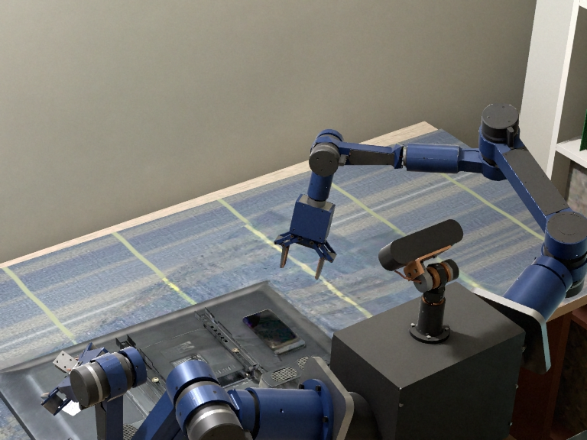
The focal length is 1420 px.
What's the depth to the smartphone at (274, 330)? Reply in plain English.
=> From the look of it, the smartphone at (274, 330) is 3.26 m from the camera.
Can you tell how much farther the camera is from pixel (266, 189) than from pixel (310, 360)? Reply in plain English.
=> In this image, pixel (266, 189) is behind pixel (310, 360) by roughly 1.47 m.
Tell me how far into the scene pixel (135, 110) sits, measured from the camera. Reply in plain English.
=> Pixel (135, 110) sits 3.60 m from the camera.
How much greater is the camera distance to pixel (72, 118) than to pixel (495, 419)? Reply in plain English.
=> Along the optical axis, pixel (72, 118) lies beyond pixel (495, 419) by 0.94 m.
